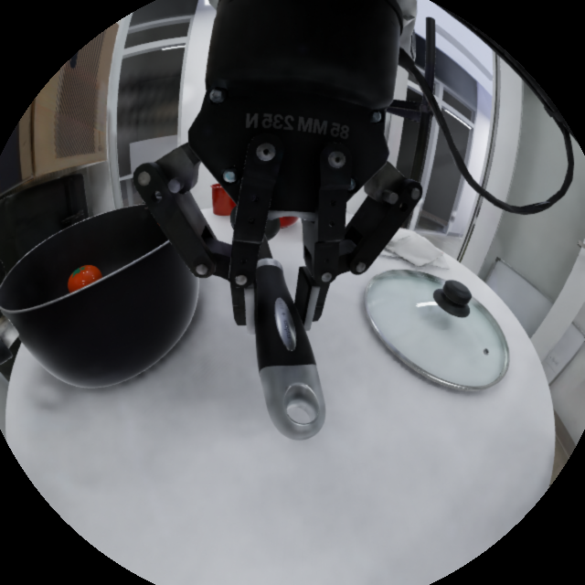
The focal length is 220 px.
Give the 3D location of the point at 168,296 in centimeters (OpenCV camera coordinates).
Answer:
(-10.0, 0.3, 16.1)

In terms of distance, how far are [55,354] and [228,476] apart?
15.5 centimetres

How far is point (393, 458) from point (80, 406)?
0.272 metres

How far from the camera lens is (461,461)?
111 mm

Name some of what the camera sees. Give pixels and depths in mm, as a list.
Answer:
- black serving spoon (296, 387): 90 mm
- glass pot lid (459, 351): 189 mm
- white towel (420, 256): 403 mm

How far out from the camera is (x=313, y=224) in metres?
0.095

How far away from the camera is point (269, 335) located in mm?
110

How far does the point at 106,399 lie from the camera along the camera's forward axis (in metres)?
0.133

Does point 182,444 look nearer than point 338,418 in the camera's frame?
Yes

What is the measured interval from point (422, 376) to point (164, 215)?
0.815 feet

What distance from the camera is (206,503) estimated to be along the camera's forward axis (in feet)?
0.297

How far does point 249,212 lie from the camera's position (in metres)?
0.079

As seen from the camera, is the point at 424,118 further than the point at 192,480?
Yes

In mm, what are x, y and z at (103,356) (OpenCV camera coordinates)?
(-141, 48, 119)

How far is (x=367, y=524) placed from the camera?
3.28 inches

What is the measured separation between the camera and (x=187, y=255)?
0.089 m

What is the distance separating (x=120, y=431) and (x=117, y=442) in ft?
0.034
